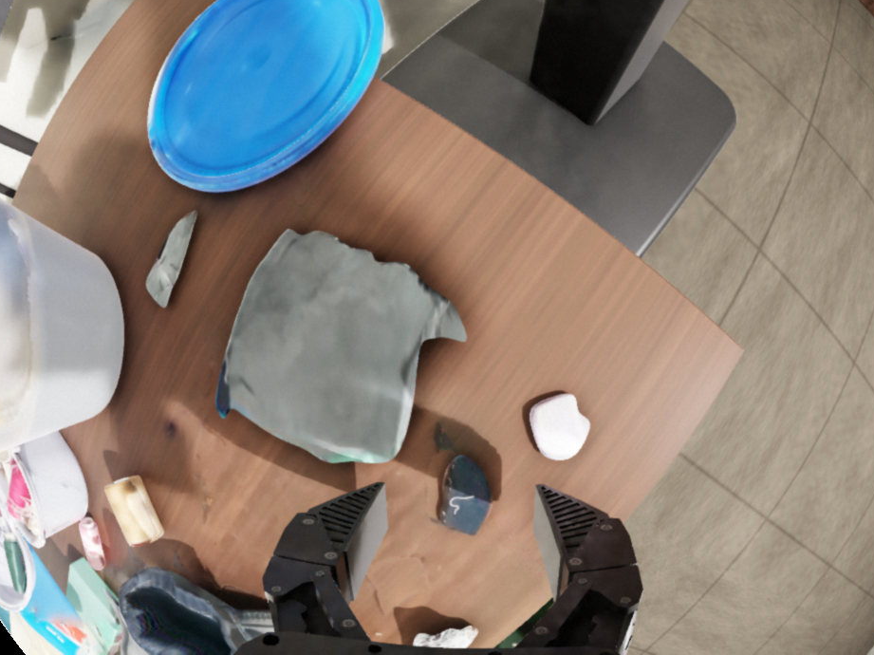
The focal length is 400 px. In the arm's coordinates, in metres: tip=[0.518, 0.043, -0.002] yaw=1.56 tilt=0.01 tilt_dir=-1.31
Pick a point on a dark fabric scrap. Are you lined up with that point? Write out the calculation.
Dark fabric scrap: at (458, 487)
Spot straight below the gripper: (461, 495)
Gap right in the image ≈ -0.001 m
Gap up in the image ≈ 0.005 m
Image right, in the arm's axes = (cos(yaw), sin(yaw)) = (cos(1.56), sin(1.56)) = (0.011, 1.000)
Image up, in the arm's axes = (-sin(yaw), cos(yaw)) = (-1.000, 0.011)
Move = gap right × image right + gap up × image up = -0.001 × (0.011, 1.000) + 0.005 × (-1.000, 0.011) = (-0.005, -0.001) m
Goal = tip + move = (0.518, 0.043) + (-0.005, -0.001) = (0.513, 0.042) m
Length of the move = √((-0.005)² + (-0.001)²) = 0.005 m
Lined up (within 0.02 m)? 0.005 < 0.02, so yes
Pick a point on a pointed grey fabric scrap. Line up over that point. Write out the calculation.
Pointed grey fabric scrap: at (174, 252)
Spot straight below the gripper: (461, 495)
Gap right in the image ≈ -0.185 m
Gap up in the image ≈ 0.134 m
Image right, in the arm's axes = (cos(yaw), sin(yaw)) = (cos(1.56), sin(1.56)) = (0.011, 1.000)
Image up, in the arm's axes = (-sin(yaw), cos(yaw)) = (-1.000, 0.011)
Move = gap right × image right + gap up × image up = -0.185 × (0.011, 1.000) + 0.134 × (-1.000, 0.011) = (-0.136, -0.184) m
Goal = tip + move = (0.518, 0.043) + (-0.136, -0.184) = (0.382, -0.141) m
Length of the move = √((-0.136)² + (-0.184)²) = 0.229 m
Lined up before the move (within 0.02 m)? 0.229 ≥ 0.02, so no
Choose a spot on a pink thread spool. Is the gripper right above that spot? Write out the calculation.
Pink thread spool: at (88, 523)
Spot straight below the gripper: (461, 495)
Gap right in the image ≈ -0.337 m
Gap up in the image ≈ -0.099 m
Image right, in the arm's axes = (cos(yaw), sin(yaw)) = (cos(1.56), sin(1.56)) = (0.011, 1.000)
Image up, in the arm's axes = (-sin(yaw), cos(yaw)) = (-1.000, 0.011)
Move = gap right × image right + gap up × image up = -0.337 × (0.011, 1.000) + (-0.099) × (-1.000, 0.011) = (0.095, -0.338) m
Goal = tip + move = (0.518, 0.043) + (0.095, -0.338) = (0.613, -0.295) m
Length of the move = √(0.095² + (-0.338)²) = 0.351 m
Lined up (within 0.02 m)? 0.351 ≥ 0.02, so no
